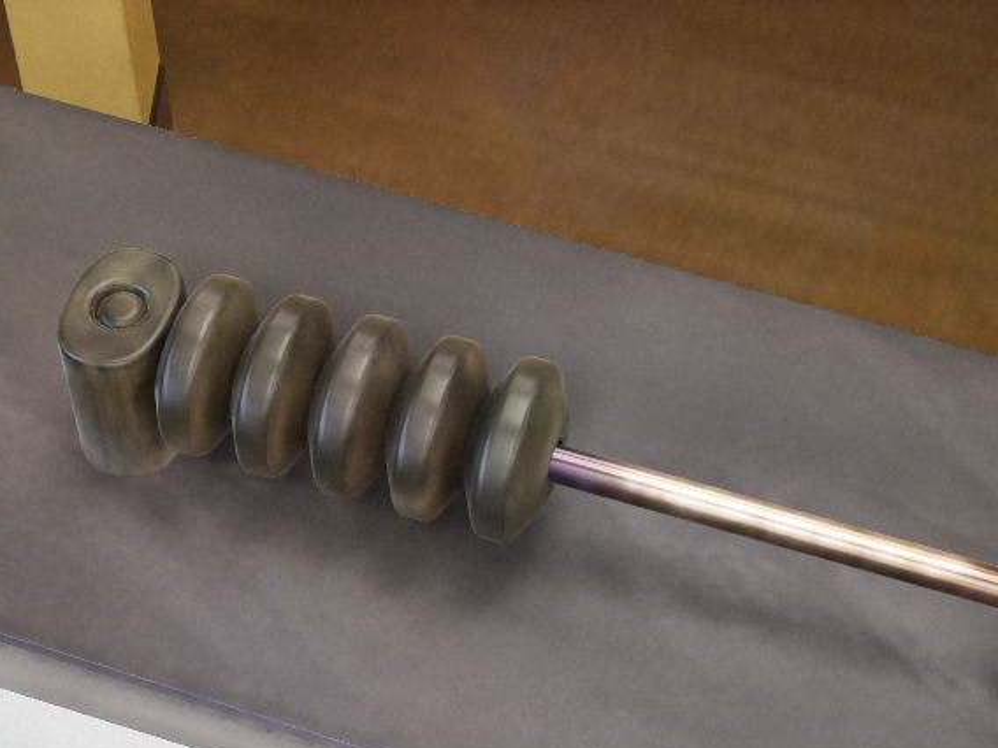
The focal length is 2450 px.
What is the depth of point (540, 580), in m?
0.409
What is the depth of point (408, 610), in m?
0.407
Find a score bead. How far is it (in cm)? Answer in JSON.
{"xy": [459, 385], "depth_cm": 38.9}
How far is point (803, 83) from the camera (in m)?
1.624
